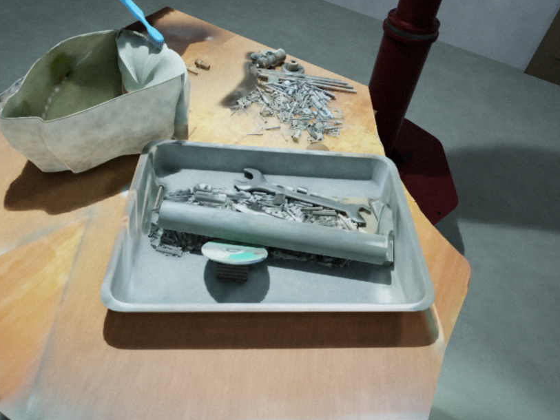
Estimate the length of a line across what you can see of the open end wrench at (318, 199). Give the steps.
Actual span ≈ 17.5 cm
Opposite edges: (250, 180), (358, 211)
Span in pixels = √((358 − 250)² + (211 − 180)²) = 112 px
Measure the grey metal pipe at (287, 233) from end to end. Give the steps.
Actual span ≈ 30.9 cm
Opposite edges: (159, 213), (387, 250)
Span in pixels = √((387 − 159)² + (250 − 213)²) = 231 px
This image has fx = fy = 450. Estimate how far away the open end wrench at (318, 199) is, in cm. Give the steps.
Distance = focal length × actual span / span in pixels = 450 × 17.5 / 112 = 70.3 cm
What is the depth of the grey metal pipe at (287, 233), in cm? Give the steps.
Distance = focal length × actual span / span in pixels = 450 × 30.9 / 231 = 60.2 cm
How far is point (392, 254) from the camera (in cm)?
63.1
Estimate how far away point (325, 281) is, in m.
0.607
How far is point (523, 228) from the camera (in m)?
1.682
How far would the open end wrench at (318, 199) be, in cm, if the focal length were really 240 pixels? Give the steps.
Distance = focal length × actual span / span in pixels = 240 × 17.5 / 112 = 37.5 cm
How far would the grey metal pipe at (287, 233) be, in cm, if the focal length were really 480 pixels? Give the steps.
Distance = focal length × actual span / span in pixels = 480 × 30.9 / 231 = 64.2 cm
